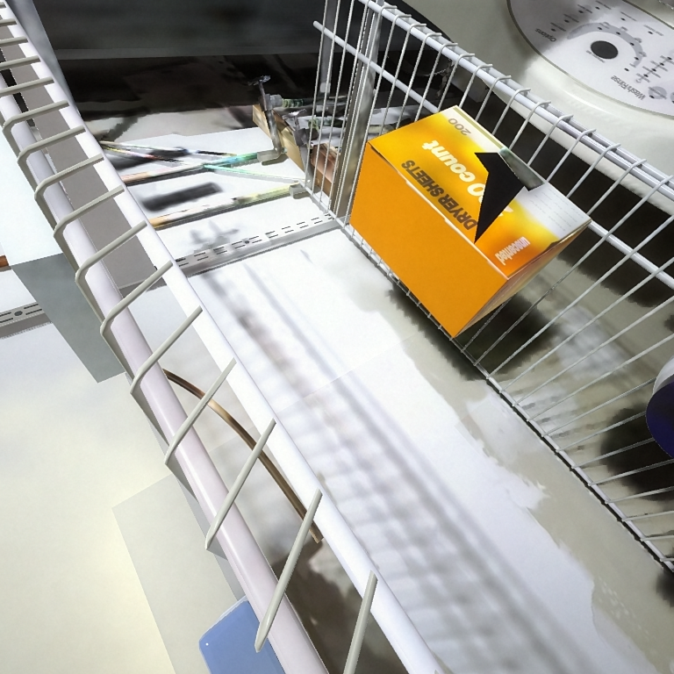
Check which of the orange box at (473, 254) and the spot at pixel (146, 78) is farther from the camera. Answer: The spot at pixel (146, 78)
What's the distance to the spot at pixel (537, 519) from the camera position, in cm? Roughly is fine. Say it as you would aloud. Answer: Forty-five centimetres
please estimate depth for the spot at pixel (631, 42)
(Unit: cm) Roughly is fine. Say it as you would aloud. Answer: Forty-three centimetres
What is the distance between the camera and the spot at pixel (14, 320), in cm? Roughly is fine. Say it as you would aloud. Answer: Forty-four centimetres
How far away from the viewer does the spot at pixel (319, 371) sit, in cm? Roughly is fine. Say it as you would aloud. Answer: Fifty-one centimetres
how far is the orange box at (473, 254) from the spot at pixel (527, 484) in real life
(Unit: cm) Roughly is fine. Say it as you would aloud. Answer: Thirty-five centimetres
Less than 70 centimetres from the camera: is that where the spot at pixel (530, 570) is? True or false? Answer: True
